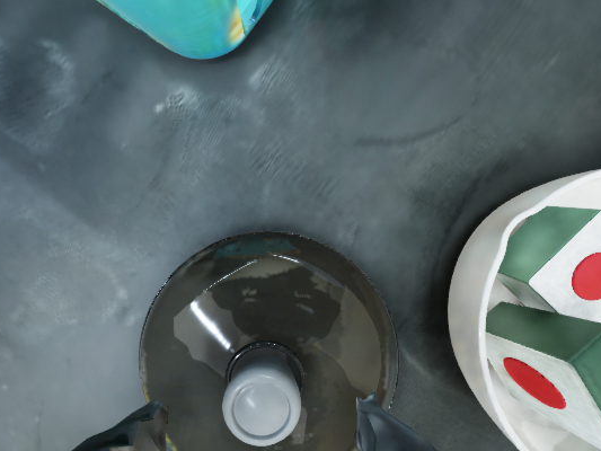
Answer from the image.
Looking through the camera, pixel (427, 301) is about 11.6cm away.
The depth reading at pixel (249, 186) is 11.0cm.
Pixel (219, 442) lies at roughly 9.6cm from the camera.
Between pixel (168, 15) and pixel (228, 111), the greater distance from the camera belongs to pixel (228, 111).
